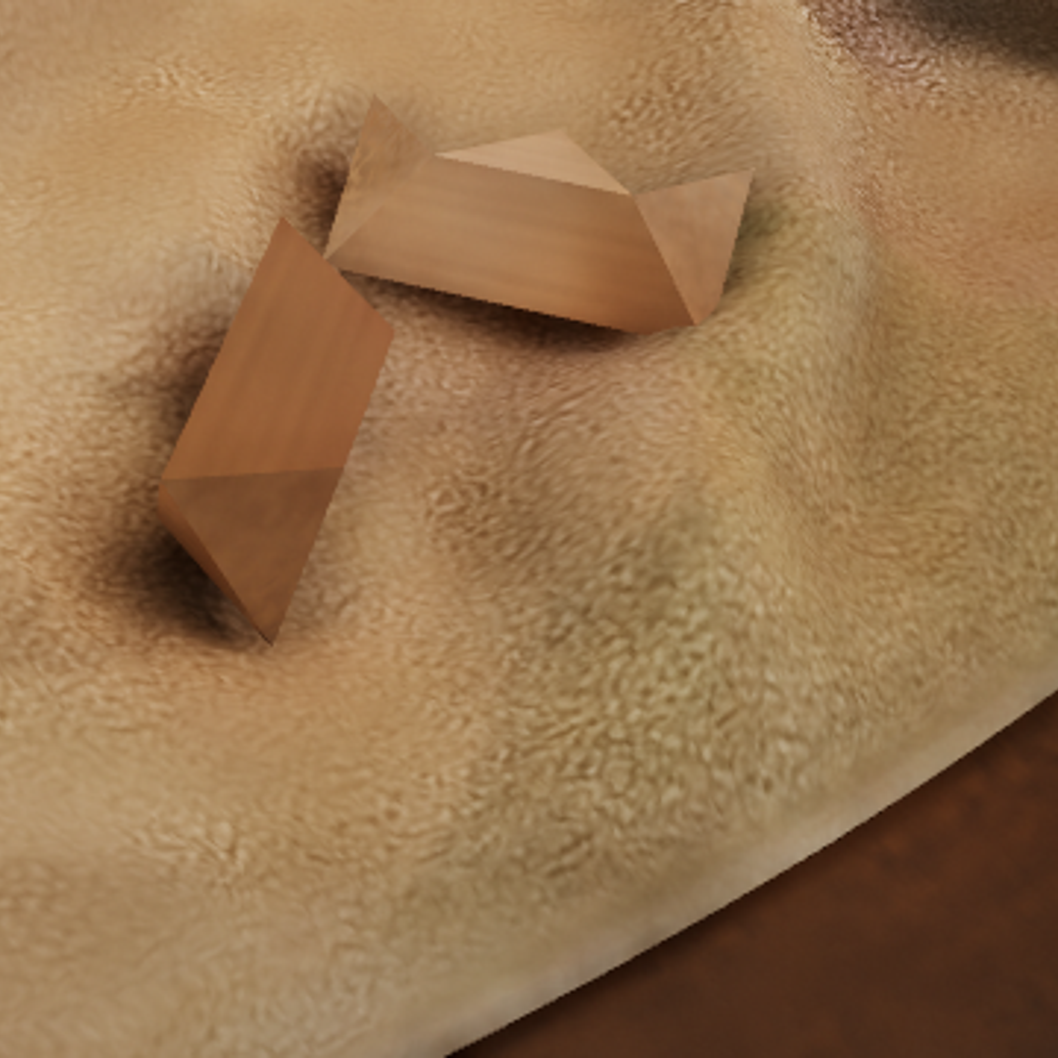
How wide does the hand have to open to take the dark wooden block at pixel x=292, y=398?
approximately 0.021 m
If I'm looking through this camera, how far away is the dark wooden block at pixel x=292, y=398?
approximately 0.339 m
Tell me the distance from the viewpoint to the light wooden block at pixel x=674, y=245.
approximately 0.375 m
